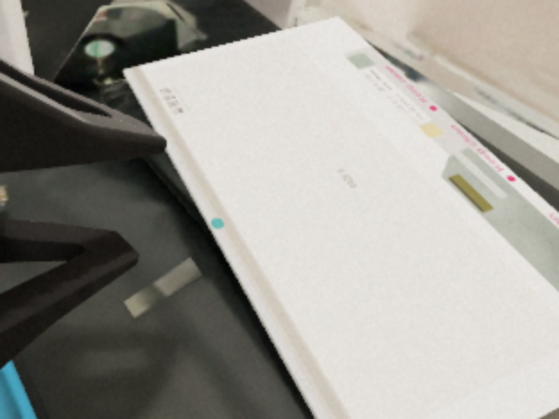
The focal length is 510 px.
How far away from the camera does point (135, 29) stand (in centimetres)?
43.4

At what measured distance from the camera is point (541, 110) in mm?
415

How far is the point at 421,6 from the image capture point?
0.426 meters

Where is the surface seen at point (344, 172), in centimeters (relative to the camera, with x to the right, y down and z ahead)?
(3.8, -2.1, 31.8)

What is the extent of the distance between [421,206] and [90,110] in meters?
0.224

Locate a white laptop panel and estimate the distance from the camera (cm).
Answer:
(339, 197), 30.3 cm

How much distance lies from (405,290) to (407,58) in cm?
26.0

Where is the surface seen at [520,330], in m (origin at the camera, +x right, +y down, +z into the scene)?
(0.115, 0.059, 0.255)

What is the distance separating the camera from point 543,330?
257 mm

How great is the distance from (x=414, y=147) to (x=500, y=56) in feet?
0.434

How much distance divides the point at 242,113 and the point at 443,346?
0.194m

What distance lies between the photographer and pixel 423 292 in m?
0.264

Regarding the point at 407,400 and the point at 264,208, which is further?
the point at 264,208

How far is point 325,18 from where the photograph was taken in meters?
0.449

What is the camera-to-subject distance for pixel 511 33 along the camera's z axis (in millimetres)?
399

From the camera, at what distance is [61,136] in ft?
0.296
